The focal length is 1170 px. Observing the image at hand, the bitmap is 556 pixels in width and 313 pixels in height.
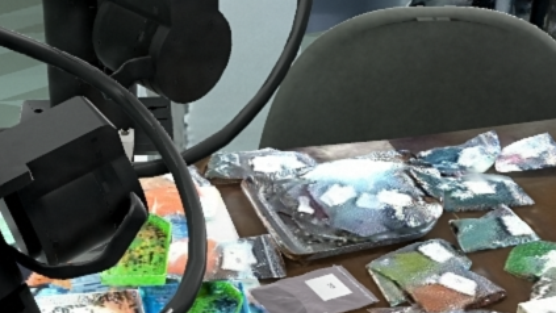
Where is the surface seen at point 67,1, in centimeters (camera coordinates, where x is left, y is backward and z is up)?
(12.4, -68.8, 9.1)

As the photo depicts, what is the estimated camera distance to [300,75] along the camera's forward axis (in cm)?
133.2

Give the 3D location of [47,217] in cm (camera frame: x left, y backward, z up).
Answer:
(11.1, -56.0, -2.9)

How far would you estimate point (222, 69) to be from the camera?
68.1 cm

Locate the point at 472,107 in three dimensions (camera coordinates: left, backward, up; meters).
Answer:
(-0.217, -1.372, 0.055)

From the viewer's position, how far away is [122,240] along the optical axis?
57.3 centimetres

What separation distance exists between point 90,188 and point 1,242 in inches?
2.03

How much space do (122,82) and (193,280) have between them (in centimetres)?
15.0

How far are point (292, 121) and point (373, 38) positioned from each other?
12.8cm

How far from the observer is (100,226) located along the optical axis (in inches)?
22.64

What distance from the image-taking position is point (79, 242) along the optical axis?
57.3cm

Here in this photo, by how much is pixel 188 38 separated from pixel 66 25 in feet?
0.296

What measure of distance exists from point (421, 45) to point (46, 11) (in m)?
0.707

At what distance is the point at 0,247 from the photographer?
563 millimetres

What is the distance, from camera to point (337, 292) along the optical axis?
0.903 meters

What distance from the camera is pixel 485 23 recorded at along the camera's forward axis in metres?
1.330

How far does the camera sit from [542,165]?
108.6 centimetres
